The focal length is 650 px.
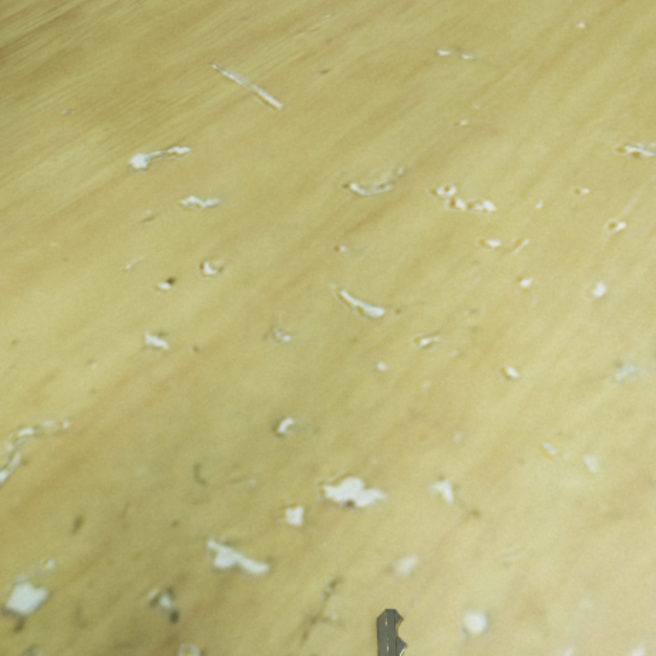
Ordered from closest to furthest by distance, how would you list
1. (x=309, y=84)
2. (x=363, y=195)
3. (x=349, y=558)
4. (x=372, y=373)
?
(x=349, y=558)
(x=372, y=373)
(x=363, y=195)
(x=309, y=84)

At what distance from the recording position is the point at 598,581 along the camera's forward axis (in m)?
0.107

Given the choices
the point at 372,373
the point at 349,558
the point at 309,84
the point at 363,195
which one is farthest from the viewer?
the point at 309,84

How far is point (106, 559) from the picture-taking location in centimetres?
11.7

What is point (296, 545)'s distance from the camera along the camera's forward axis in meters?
0.115

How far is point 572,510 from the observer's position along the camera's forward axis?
115 mm

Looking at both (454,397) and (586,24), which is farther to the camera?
(586,24)

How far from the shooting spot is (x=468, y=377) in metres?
0.134

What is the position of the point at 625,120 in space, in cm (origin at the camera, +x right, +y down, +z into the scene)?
(8.2, -5.6, 18.0)

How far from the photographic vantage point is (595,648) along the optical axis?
0.100m

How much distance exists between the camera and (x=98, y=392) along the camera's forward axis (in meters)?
0.139

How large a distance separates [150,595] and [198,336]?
0.186ft

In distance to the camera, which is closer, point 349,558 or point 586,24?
point 349,558

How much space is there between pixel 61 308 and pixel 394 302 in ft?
0.254

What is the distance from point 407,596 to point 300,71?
15.8 centimetres

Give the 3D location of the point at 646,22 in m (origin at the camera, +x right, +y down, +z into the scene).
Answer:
(0.100, -0.094, 0.208)

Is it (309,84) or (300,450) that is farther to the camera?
(309,84)

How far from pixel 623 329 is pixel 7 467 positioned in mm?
131

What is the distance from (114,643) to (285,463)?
0.043 meters

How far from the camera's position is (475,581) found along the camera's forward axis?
0.109 meters

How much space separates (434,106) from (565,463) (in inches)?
4.47

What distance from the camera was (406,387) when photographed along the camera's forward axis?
0.134 m

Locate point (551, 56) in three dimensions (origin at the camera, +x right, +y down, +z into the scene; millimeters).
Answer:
(67, -81, 200)
